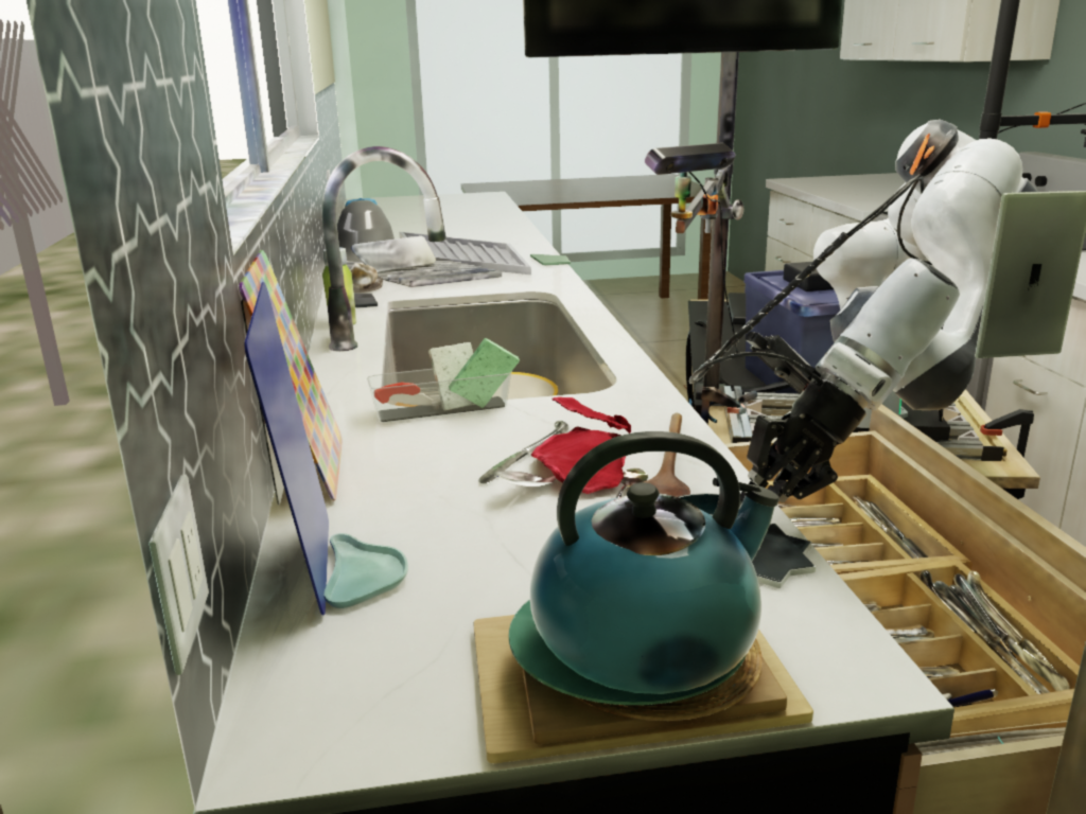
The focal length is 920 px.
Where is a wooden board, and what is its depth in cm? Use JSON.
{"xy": [490, 644], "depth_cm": 90.1}
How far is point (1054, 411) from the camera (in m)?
2.364
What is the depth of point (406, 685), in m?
0.866
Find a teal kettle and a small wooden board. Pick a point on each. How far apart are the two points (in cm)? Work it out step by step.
Teal kettle: pixel (652, 609), depth ≈ 74.2 cm
Small wooden board: pixel (564, 718), depth ≈ 78.0 cm
Offset in the image plane ≈ 12.2 cm
Depth offset = 78.0 - 74.2 = 3.8 cm
Total distance = √(offset in the image plane² + depth offset²) = √(12.2² + 3.8²) = 12.8 cm
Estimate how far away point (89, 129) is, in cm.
60.4
